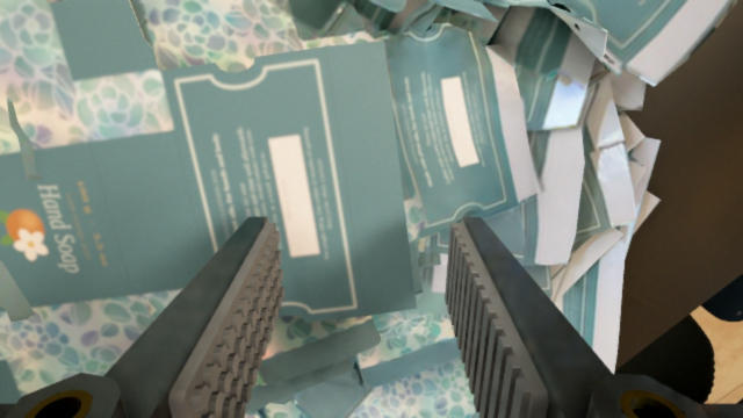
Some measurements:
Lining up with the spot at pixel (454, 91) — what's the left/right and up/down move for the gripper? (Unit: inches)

Right: 1.3 inches, up: 1.3 inches.

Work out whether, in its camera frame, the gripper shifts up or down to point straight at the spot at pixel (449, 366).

Down.

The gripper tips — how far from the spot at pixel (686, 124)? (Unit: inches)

Around 8.4 inches.

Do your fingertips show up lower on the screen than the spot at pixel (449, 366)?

No.

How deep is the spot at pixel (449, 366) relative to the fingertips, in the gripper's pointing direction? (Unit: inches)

Around 2.2 inches.

